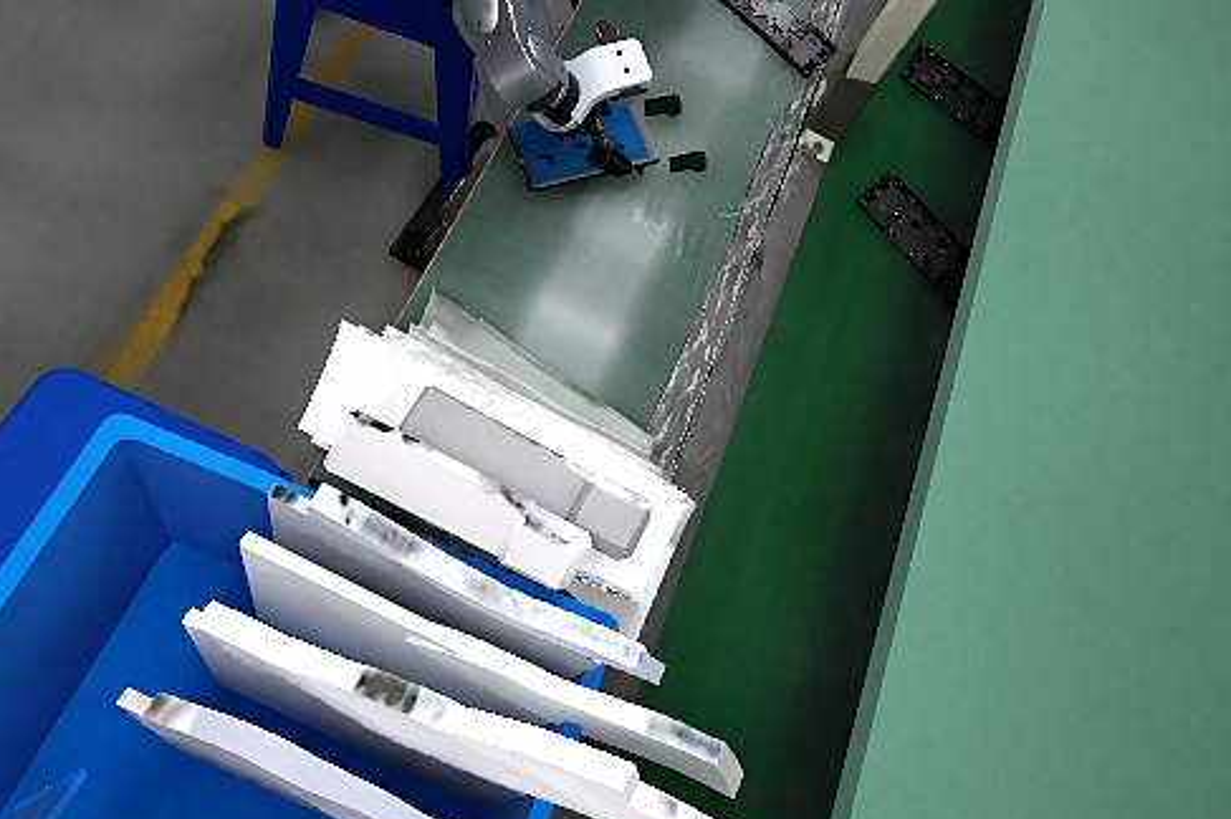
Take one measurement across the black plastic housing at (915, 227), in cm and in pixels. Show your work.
Actual span ~ 15.2 cm
Opposite edges: (874, 183), (957, 271)
Span in the image = sqrt((957 - 874)**2 + (271 - 183)**2) = 121 px
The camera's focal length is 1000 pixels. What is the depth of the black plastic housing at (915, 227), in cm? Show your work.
Depth = focal length * actual span / span in the image = 1000 * 15.2 / 121 = 125.6 cm
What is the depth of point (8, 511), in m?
1.036
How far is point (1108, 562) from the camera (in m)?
0.564
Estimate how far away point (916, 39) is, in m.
1.385
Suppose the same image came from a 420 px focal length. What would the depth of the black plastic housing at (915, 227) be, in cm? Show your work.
Depth = focal length * actual span / span in the image = 420 * 15.2 / 121 = 52.8 cm
